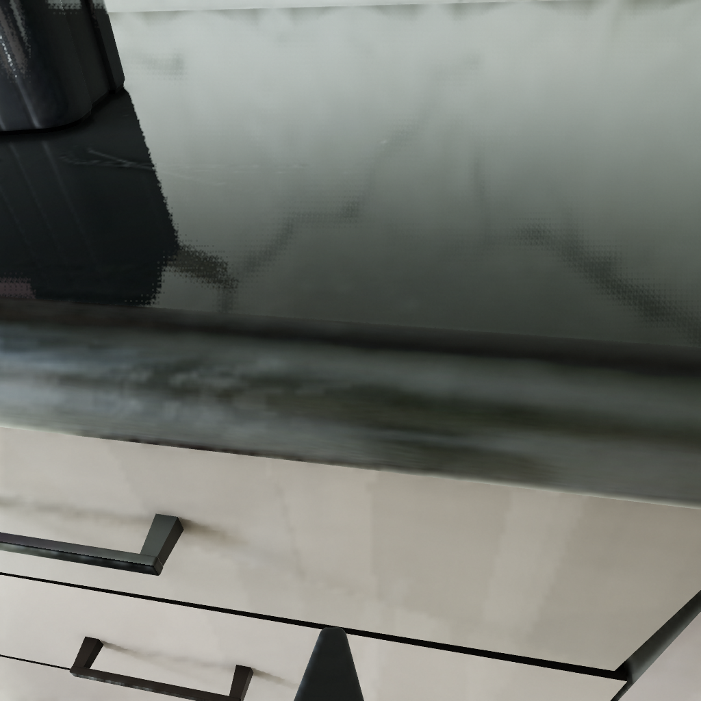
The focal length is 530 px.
how far away is the surface at (537, 205) from the camera in this shot
[cm] -> 19.8 centimeters
What's the depth to the surface at (302, 469), in cm? -> 21.0 centimeters
What is the Euclidean distance between the surface at (351, 477) and the surface at (360, 608), in cm? -> 12.4 centimeters
between the surface at (597, 632) and the surface at (190, 432) which is further from camera -> The surface at (597, 632)
distance from camera to the surface at (360, 608), in cm? -> 29.1 centimeters
What's the distance from my viewpoint to the surface at (179, 488), in cm? -> 23.8 centimeters
